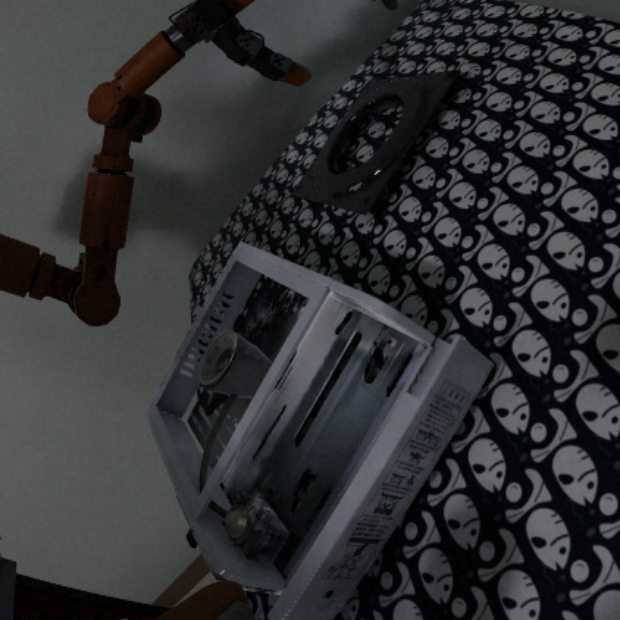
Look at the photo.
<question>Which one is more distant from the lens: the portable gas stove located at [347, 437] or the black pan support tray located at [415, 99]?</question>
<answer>The black pan support tray.</answer>
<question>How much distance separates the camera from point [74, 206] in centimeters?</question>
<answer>99.7 centimetres.</answer>
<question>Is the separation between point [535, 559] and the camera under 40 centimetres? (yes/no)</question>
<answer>Yes.</answer>
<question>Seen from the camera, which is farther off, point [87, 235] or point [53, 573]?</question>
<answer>Point [53, 573].</answer>
